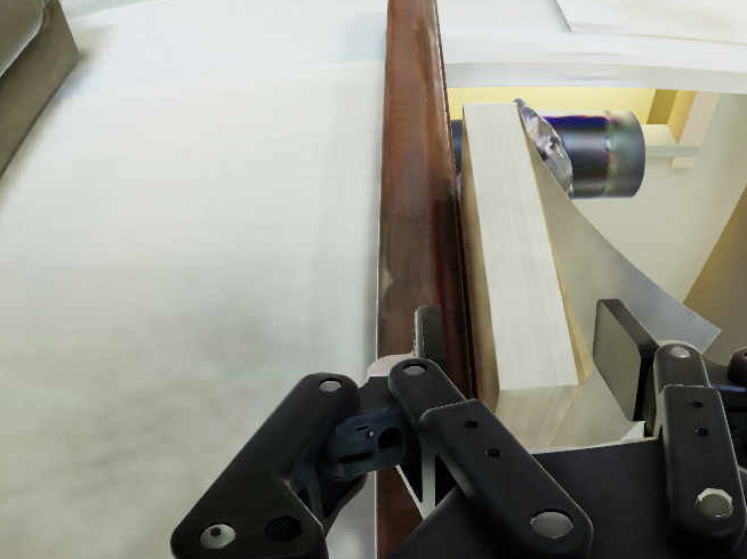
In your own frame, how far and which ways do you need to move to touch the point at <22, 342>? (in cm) The point at <22, 342> is 28.2 cm to the left, 6.6 cm down and 10.6 cm forward.
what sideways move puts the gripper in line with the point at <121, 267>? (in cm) Something like 22.2 cm to the left.
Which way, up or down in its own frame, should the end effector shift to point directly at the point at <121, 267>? In gripper coordinates, the vertical direction toward the point at <121, 267> is down.
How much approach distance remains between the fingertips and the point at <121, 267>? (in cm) Close to 15.4 cm.
